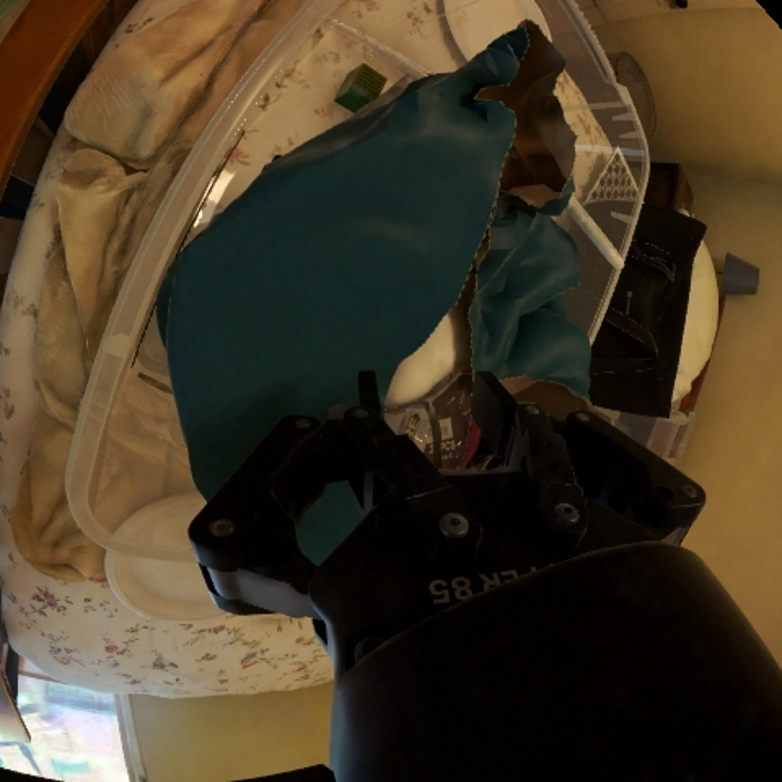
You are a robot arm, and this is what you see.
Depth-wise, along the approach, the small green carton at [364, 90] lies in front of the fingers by 299 millimeters.
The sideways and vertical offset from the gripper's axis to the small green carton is 13 millimeters to the left and 233 millimeters up.
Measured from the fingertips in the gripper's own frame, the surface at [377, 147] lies 21 millimeters to the left, 104 millimeters up and 7 millimeters forward.
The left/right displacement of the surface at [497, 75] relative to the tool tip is 34 millimeters to the right.
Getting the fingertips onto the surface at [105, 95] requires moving 251 millimeters to the left, 218 millimeters up and 166 millimeters forward.
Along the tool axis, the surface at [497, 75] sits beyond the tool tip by 16 millimeters.
